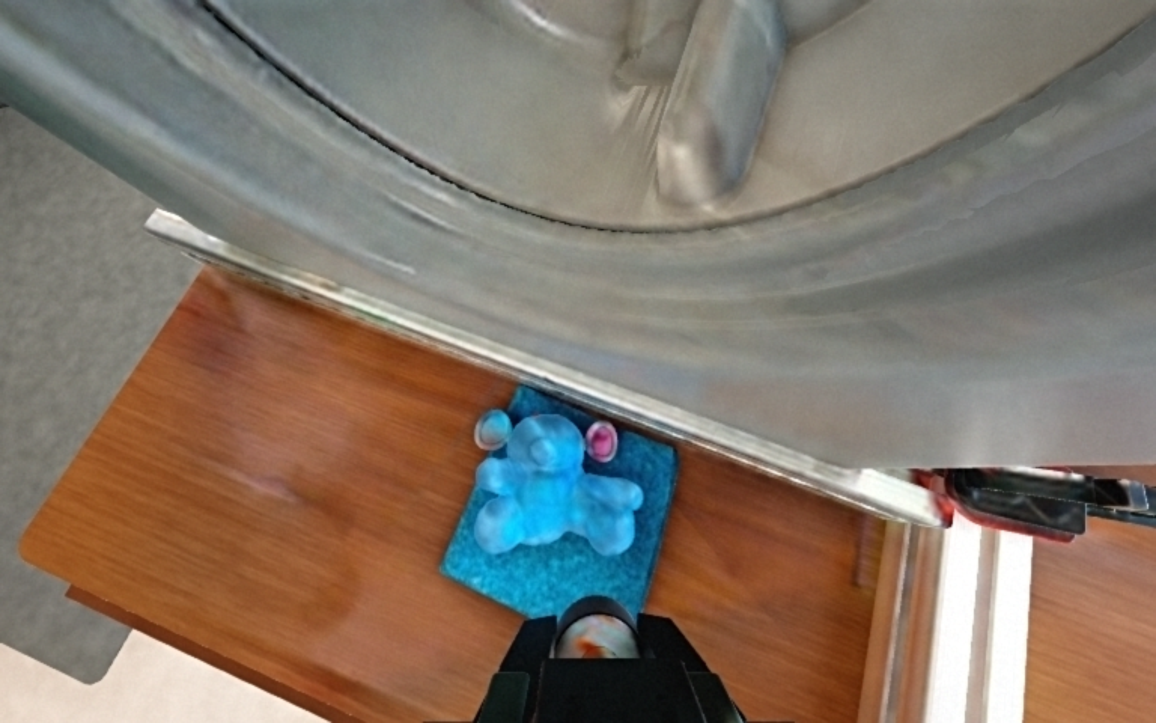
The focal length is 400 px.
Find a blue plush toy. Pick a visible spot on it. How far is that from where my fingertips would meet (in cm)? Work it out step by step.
Where the fingertips would meet: at (597, 648), depth ≈ 14.6 cm
Blue plush toy: at (572, 500), depth ≈ 19.1 cm
Forward = object depth − fingertip depth = 19.1 − 14.6 = 4.5 cm
Right of the fingertips ≈ -0.9 cm
Down from the fingertips ≈ -3.8 cm
Total distance = √(forward² + right² + down²) = √(4.5² + (-0.9)² + (-3.8)²) = 6.0 cm
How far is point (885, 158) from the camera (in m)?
0.093
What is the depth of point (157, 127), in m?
0.126
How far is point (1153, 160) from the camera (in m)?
0.061
